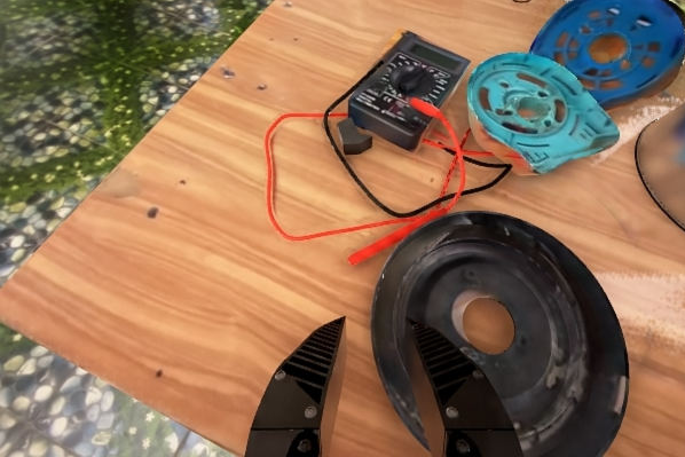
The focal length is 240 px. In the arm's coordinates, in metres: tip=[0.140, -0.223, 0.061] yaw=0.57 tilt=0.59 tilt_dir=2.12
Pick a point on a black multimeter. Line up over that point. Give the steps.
Black multimeter: at (440, 73)
Going straight down, the gripper lands at: (374, 334)
Error right in the picture ≈ 0.066 m
Error up in the picture ≈ 0.231 m
Picture right, in the arm's axes = (cos(yaw), sin(yaw)) = (cos(0.57), sin(0.57)) = (0.842, 0.540)
Picture up, in the arm's axes = (-sin(yaw), cos(yaw)) = (-0.540, 0.842)
Move = error right × picture right + error up × picture up = 0.066 × (0.842, 0.540) + 0.231 × (-0.540, 0.842) = (-0.069, 0.230) m
Goal = tip + move = (0.140, -0.223) + (-0.069, 0.230) = (0.071, 0.007) m
Length of the move = √((-0.069)² + 0.230²) = 0.240 m
Already lined up (within 0.02 m)? 0.240 ≥ 0.02, so no
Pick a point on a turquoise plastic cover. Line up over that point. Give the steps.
Turquoise plastic cover: at (526, 100)
Going straight down, the gripper lands at: (374, 334)
Error right in the picture ≈ 0.142 m
Error up in the picture ≈ 0.199 m
Picture right, in the arm's axes = (cos(yaw), sin(yaw)) = (cos(0.57), sin(0.57)) = (0.842, 0.540)
Picture up, in the arm's axes = (-sin(yaw), cos(yaw)) = (-0.540, 0.842)
Move = error right × picture right + error up × picture up = 0.142 × (0.842, 0.540) + 0.199 × (-0.540, 0.842) = (0.012, 0.244) m
Goal = tip + move = (0.140, -0.223) + (0.012, 0.244) = (0.152, 0.021) m
Length of the move = √(0.012² + 0.244²) = 0.244 m
Already lined up (within 0.02 m)? 0.244 ≥ 0.02, so no
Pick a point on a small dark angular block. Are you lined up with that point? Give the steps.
Small dark angular block: at (360, 143)
Going straight down, the gripper lands at: (374, 334)
Error right in the picture ≈ -0.011 m
Error up in the picture ≈ 0.154 m
Picture right, in the arm's axes = (cos(yaw), sin(yaw)) = (cos(0.57), sin(0.57)) = (0.842, 0.540)
Picture up, in the arm's axes = (-sin(yaw), cos(yaw)) = (-0.540, 0.842)
Move = error right × picture right + error up × picture up = -0.011 × (0.842, 0.540) + 0.154 × (-0.540, 0.842) = (-0.092, 0.124) m
Goal = tip + move = (0.140, -0.223) + (-0.092, 0.124) = (0.048, -0.099) m
Length of the move = √((-0.092)² + 0.124²) = 0.154 m
Lined up (within 0.02 m)? 0.154 ≥ 0.02, so no
